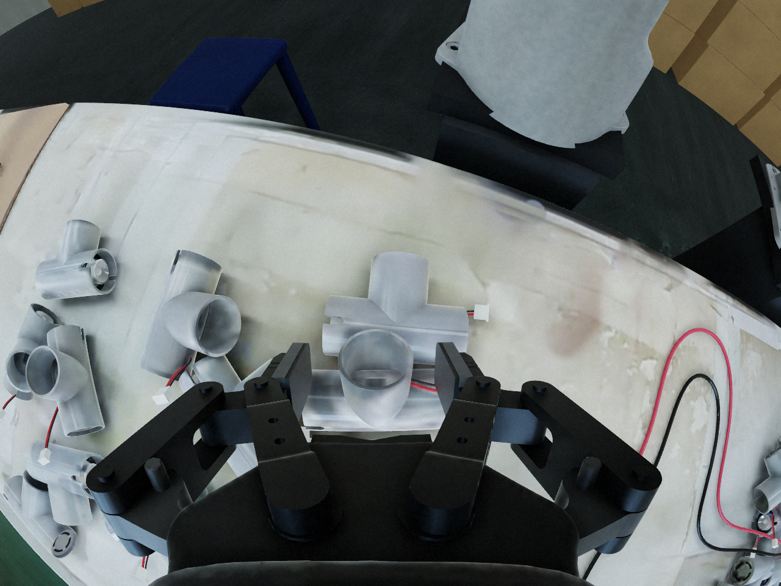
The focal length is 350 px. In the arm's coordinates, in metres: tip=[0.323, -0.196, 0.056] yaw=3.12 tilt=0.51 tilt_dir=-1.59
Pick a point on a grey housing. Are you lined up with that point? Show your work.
Grey housing: pixel (78, 248)
Going straight down, the gripper lands at: (373, 369)
Offset right in the picture: about -0.220 m
Offset up in the picture: about 0.072 m
Picture right, in the arm's axes = (cos(yaw), sin(yaw)) = (cos(3.12), sin(3.12)) = (-1.000, 0.022)
Picture up, in the arm's axes = (-sin(yaw), cos(yaw)) = (-0.022, -1.000)
Move = offset right * picture right + offset up * picture up = -0.220 * (-1.000, 0.022) + 0.072 * (-0.022, -1.000) = (0.218, -0.077) m
New position = tip + move = (0.323, -0.196) + (0.218, -0.077) = (0.541, -0.273) m
Distance to move = sqrt(0.218^2 + (-0.077)^2) = 0.231 m
Lined up (within 0.02 m)? 0.231 >= 0.02, so no
